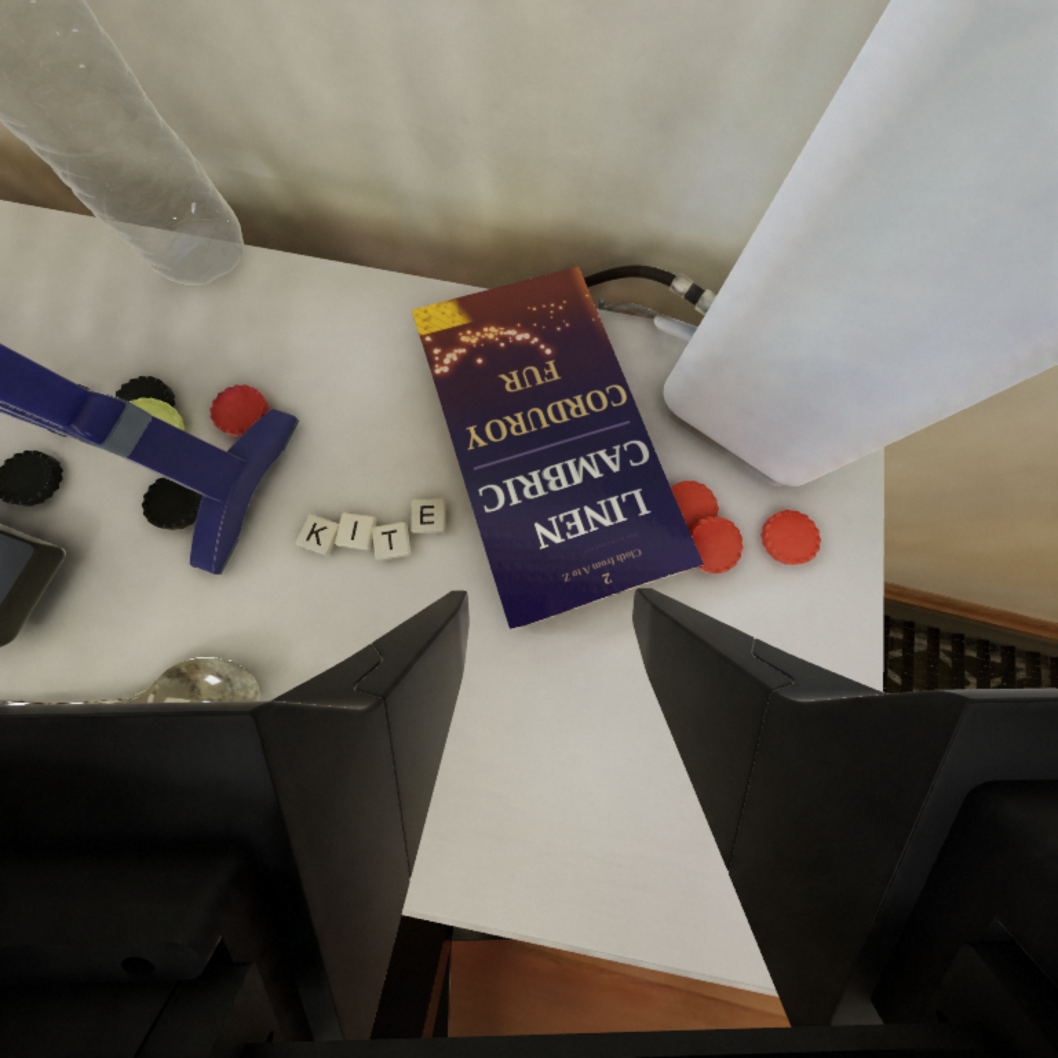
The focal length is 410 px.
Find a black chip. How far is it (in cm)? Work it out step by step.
Pixel: (36, 470)
Endpoints: (31, 450), (31, 506)
Size in pixels = 506 - 450 = 56 px
Physical size ≈ 3.4 cm
Distance = focal length * physical size / size in pixels = 410 * 3.4 / 56 = 24.9 cm
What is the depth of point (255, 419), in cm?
24.5
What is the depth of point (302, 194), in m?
0.297
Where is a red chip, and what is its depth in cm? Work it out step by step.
Pixel: (795, 547)
Endpoints: (762, 537), (820, 537)
Size in pixels = 820 - 762 = 58 px
Physical size ≈ 3.4 cm
Distance = focal length * physical size / size in pixels = 410 * 3.4 / 58 = 24.0 cm
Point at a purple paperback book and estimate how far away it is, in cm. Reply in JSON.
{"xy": [565, 537], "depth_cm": 21.0}
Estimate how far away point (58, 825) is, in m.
0.036
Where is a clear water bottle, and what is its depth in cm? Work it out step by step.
Pixel: (116, 120)
Endpoints: (58, 176), (155, 107)
Size in pixels = sqrt((155 - 58)^2 + (176 - 107)^2) = 119 px
Physical size ≈ 5.9 cm
Distance = focal length * physical size / size in pixels = 410 * 5.9 / 119 = 20.3 cm
